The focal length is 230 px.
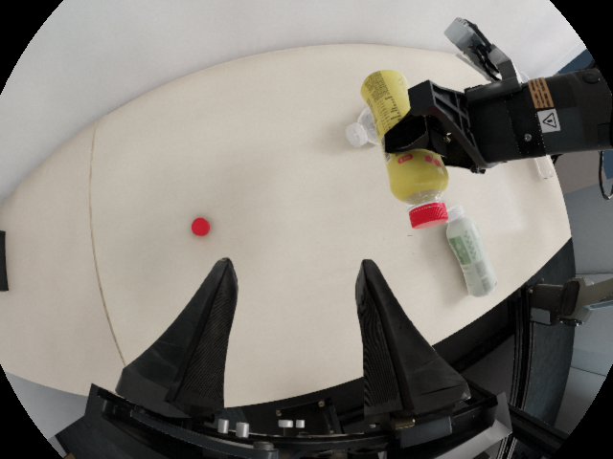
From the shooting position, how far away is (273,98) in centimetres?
39.6

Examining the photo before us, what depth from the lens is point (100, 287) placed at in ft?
1.06

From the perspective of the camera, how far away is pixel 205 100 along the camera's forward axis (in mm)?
389

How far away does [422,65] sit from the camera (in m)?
0.44

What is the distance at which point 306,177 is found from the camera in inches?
14.85

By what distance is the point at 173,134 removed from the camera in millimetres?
375

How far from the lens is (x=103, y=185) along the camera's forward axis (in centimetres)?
35.3

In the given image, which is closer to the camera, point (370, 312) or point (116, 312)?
point (370, 312)

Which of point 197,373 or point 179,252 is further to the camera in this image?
point 179,252

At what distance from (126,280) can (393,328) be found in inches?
17.92

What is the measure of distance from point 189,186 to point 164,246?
11.3 cm

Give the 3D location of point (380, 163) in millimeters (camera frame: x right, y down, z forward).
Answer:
(134, -120, 390)

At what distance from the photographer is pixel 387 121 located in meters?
0.21

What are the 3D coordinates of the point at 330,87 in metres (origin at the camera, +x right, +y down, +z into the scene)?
(0.050, -0.290, 0.408)

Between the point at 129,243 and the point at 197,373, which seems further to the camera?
the point at 129,243

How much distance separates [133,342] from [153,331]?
65 millimetres

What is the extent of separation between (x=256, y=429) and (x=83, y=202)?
63.3 cm
